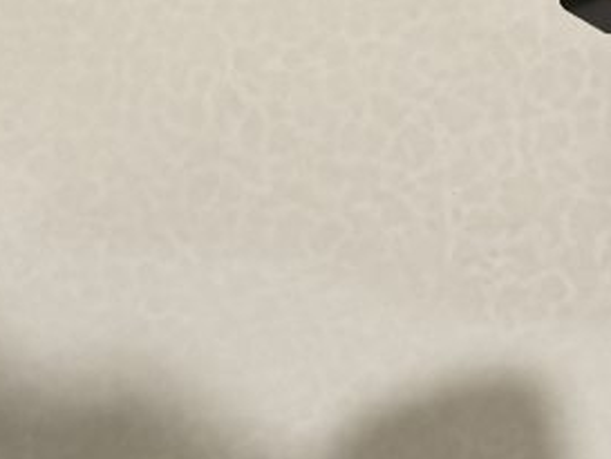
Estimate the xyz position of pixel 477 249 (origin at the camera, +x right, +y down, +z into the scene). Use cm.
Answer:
(5.6, 0.7, 136.0)

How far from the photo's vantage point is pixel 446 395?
134.2cm

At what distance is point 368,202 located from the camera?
1.377 metres

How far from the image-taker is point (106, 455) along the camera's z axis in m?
1.363

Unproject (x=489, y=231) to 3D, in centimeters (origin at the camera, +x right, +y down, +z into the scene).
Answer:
(6.0, 0.1, 136.2)

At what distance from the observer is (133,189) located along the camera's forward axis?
1.401 m

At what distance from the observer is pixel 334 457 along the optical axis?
1.342 meters

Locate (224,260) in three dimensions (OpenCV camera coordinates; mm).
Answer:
(-27, 10, 1382)

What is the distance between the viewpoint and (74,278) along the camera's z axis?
4.569 feet

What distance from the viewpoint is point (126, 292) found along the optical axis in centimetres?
138.6

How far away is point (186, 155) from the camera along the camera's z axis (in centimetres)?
140.1

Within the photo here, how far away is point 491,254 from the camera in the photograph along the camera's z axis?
1.358m
